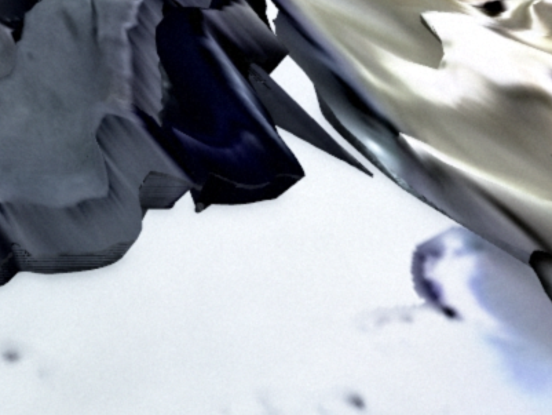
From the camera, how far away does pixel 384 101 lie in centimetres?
73.9

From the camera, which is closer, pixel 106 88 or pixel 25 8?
pixel 106 88

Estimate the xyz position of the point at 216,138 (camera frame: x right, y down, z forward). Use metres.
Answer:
(-0.059, -0.069, 0.665)

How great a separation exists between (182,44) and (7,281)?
28.6 cm

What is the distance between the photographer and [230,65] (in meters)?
0.684

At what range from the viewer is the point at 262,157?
2.200 feet

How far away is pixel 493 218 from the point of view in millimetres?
709

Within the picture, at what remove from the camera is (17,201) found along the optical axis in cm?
58.6

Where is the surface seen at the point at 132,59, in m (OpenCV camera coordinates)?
(-0.146, -0.151, 0.680)

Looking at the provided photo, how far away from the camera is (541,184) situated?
2.383ft

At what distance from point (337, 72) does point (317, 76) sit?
0.92 inches

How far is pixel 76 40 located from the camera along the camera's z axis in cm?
70.4

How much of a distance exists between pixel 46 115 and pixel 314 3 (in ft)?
1.009

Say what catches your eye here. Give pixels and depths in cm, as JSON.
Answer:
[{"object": "cream garment", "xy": [471, 65], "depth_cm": 68.3}]

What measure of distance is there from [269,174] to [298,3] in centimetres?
19.7

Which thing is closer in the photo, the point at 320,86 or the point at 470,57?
the point at 470,57

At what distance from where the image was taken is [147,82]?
687mm

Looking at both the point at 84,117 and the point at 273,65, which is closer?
the point at 84,117
